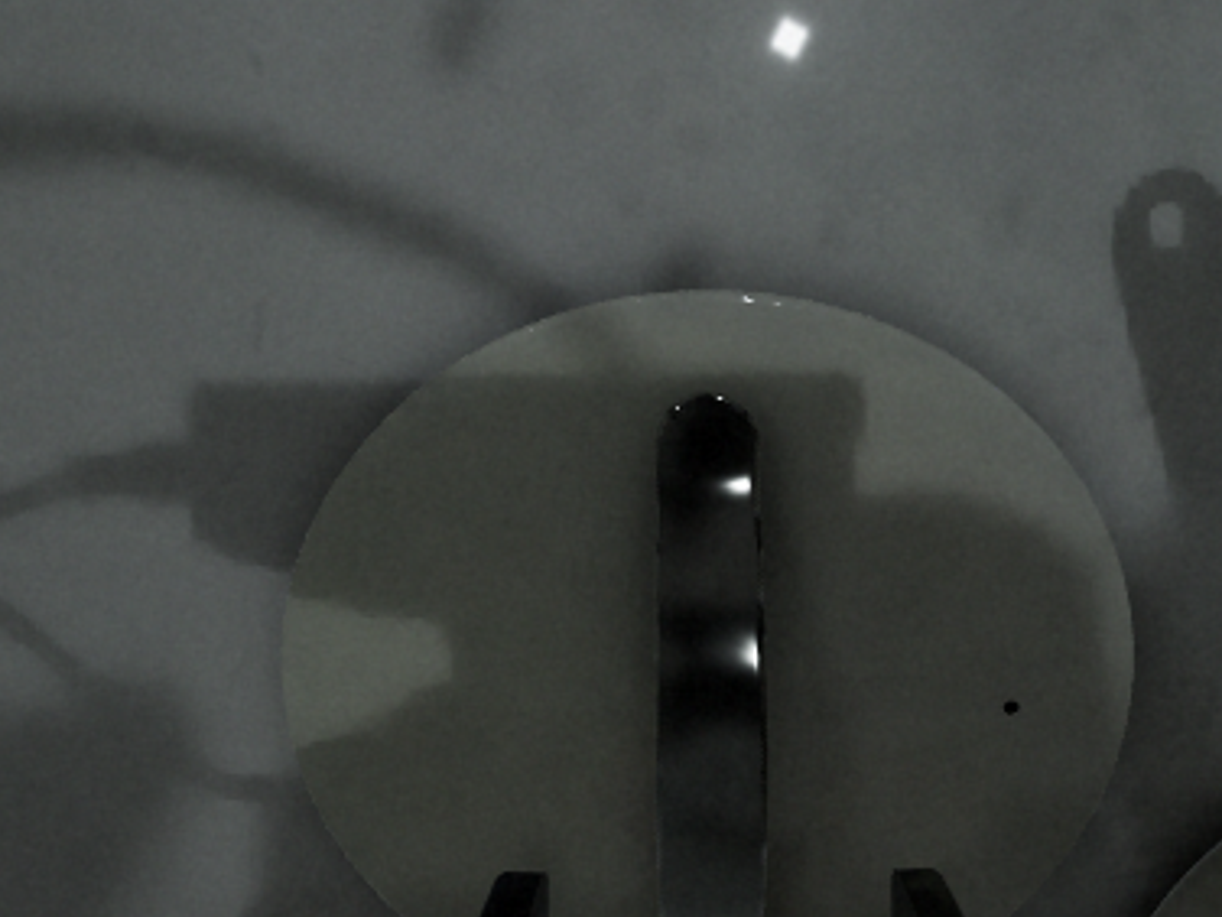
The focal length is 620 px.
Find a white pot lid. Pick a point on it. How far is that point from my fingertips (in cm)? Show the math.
Where the fingertips would meet: pixel (721, 903), depth ≈ 9.8 cm
White pot lid: pixel (853, 625), depth ≈ 14.3 cm
Ahead = object depth - fingertip depth = 14.3 - 9.8 = 4.5 cm
Right of the fingertips ≈ 3.2 cm
Down from the fingertips ≈ -2.6 cm
Straight-line distance = sqrt(ahead^2 + right^2 + down^2) = sqrt(4.5^2 + 3.2^2 + (-2.6)^2) = 6.1 cm
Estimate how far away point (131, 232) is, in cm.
13.8
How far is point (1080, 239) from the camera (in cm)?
13.9
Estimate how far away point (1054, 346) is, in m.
0.144
